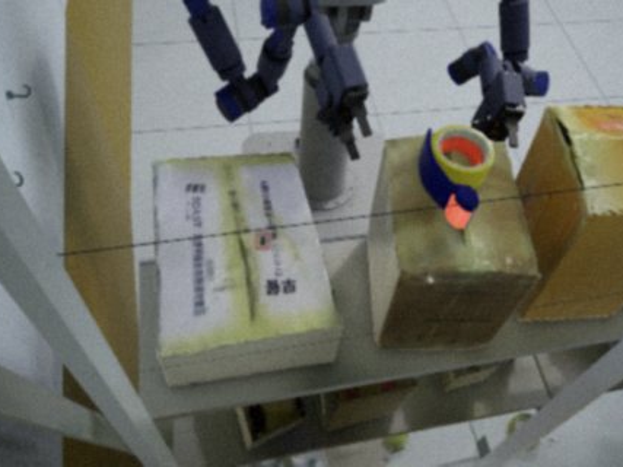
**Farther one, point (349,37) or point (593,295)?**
Point (349,37), by depth.

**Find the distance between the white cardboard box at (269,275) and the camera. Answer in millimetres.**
I'd say 948mm.

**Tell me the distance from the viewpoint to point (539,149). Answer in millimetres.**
958mm from the camera.

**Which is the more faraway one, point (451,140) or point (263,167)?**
Point (263,167), by depth.

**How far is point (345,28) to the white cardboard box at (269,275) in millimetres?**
Close to 856mm.

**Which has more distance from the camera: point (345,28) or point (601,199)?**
I'd go with point (345,28).

